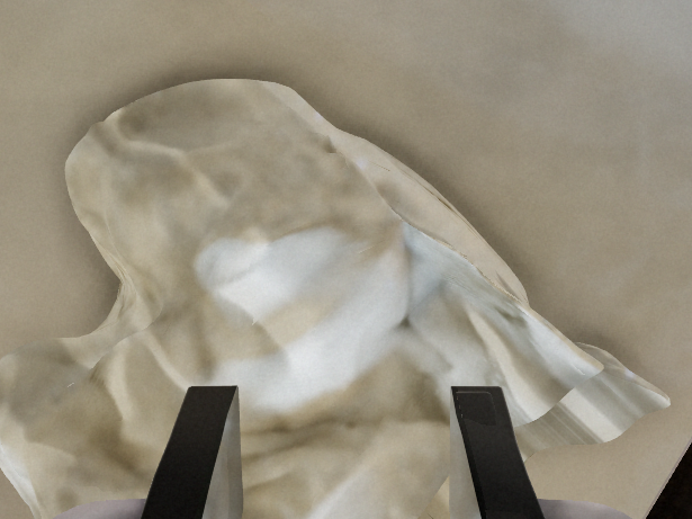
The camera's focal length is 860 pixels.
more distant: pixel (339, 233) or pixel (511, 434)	Pixel (339, 233).
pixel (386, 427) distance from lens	24.7 centimeters.
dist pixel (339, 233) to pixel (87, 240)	13.8 centimeters.
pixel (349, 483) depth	23.8 centimeters.
